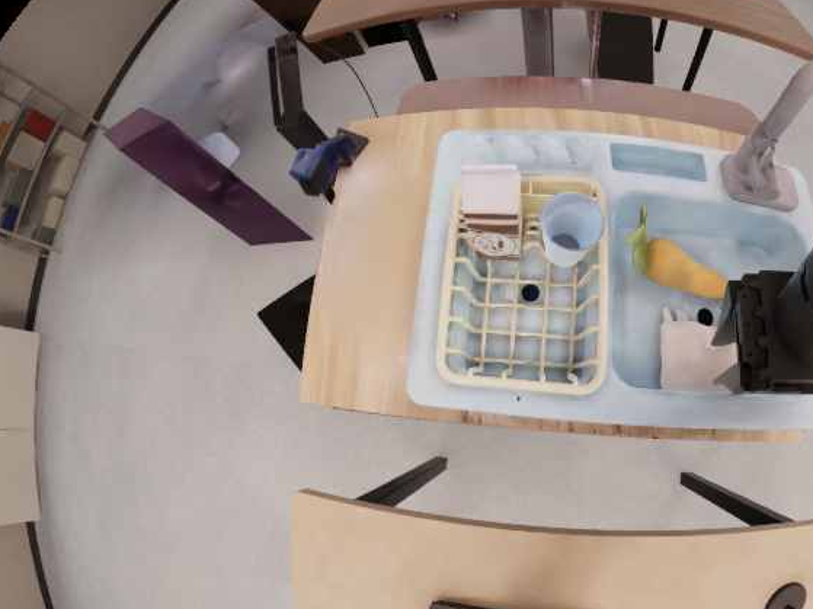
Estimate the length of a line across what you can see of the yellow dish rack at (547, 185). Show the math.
Physical size ≈ 13.2 cm
Edges: (443, 275), (607, 287)
Size in the image = √((607 − 443)² + (287 − 275)²) = 164 px
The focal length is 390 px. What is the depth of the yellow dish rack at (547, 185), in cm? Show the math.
Distance = focal length × physical size / size in the image = 390 × 13.2 / 164 = 31.4 cm
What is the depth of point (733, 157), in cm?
26.2
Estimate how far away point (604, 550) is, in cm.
36.7
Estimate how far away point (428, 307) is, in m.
0.317
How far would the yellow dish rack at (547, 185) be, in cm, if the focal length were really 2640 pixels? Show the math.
Distance = focal length × physical size / size in the image = 2640 × 13.2 / 164 = 212.5 cm
